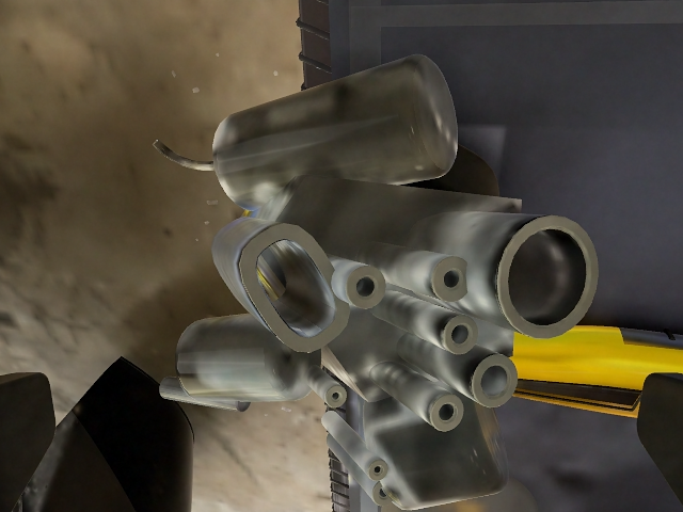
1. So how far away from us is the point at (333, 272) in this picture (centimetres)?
8.1 centimetres
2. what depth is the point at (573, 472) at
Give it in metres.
0.194 metres
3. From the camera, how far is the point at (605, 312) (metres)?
0.155 metres
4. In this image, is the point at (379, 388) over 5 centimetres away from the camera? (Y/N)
Y
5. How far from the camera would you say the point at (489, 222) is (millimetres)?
75 millimetres
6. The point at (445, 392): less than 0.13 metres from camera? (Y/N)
Y
